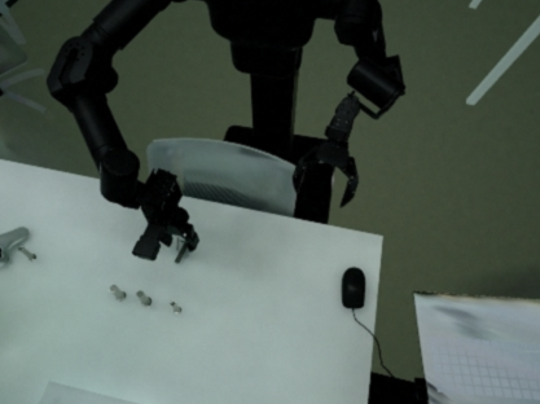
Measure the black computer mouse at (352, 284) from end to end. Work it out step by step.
Real size ≈ 11.0 cm
Endpoints: (352, 266), (352, 307)
Size in pixels = 307 - 266 = 41 px
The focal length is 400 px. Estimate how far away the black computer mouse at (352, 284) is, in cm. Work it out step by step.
Distance from the camera = focal length · real size / size in pixels = 400 · 11.0 / 41 = 107.3 cm
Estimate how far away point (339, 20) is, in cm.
87.1
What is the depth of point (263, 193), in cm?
122.6
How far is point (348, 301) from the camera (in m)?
1.045
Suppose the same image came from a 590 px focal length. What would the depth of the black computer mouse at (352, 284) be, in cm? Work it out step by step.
Distance from the camera = focal length · real size / size in pixels = 590 · 11.0 / 41 = 158.3 cm
